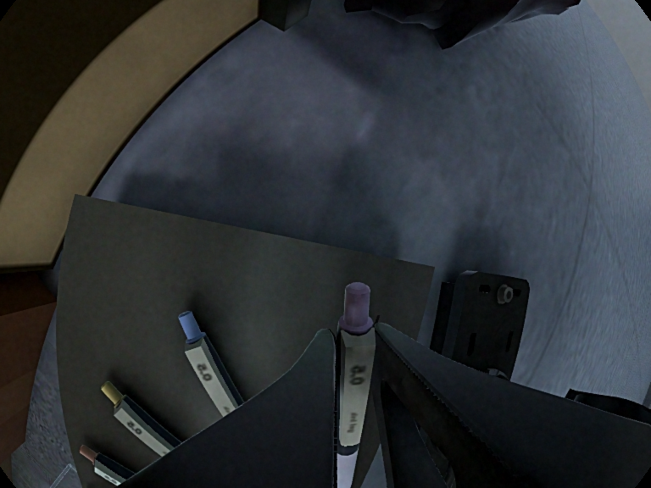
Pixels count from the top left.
Q: How far vertically does the pen at 201,347 sit from the gripper's forward line, in the gripper's own frame? Tell me briefly.
A: Target offset 1.0 cm down.
Q: How far is the pen at 201,347 laterally from where the fingertips are? Tell me briefly.
A: I'd say 5.4 cm to the left.
